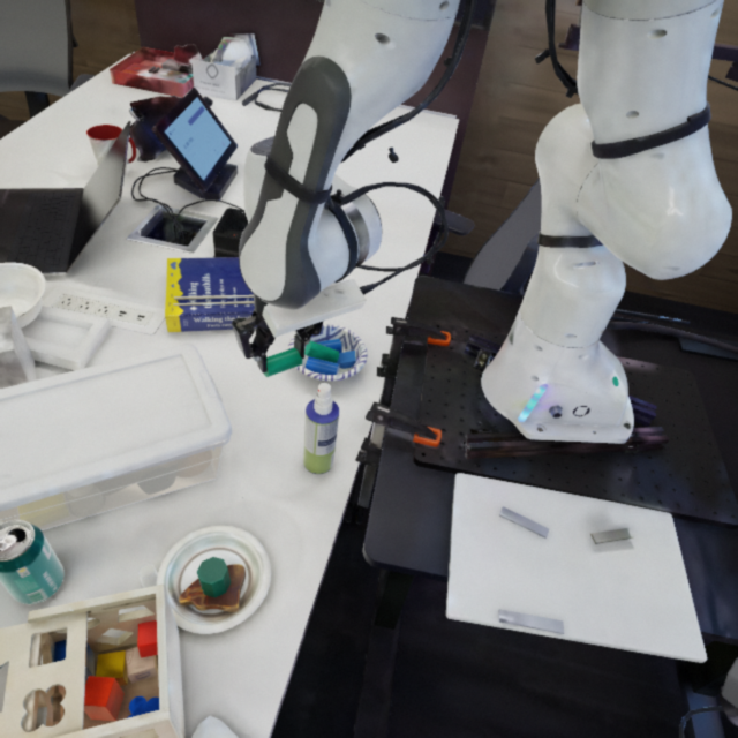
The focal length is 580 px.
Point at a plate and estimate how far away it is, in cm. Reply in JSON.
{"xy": [198, 543], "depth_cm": 84.1}
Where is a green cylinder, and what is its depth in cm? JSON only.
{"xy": [291, 355], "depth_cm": 90.7}
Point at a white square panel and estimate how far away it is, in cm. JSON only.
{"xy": [562, 550], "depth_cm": 73.5}
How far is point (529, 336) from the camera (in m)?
0.753
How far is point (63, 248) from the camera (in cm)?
126.6
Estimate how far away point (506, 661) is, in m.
1.512
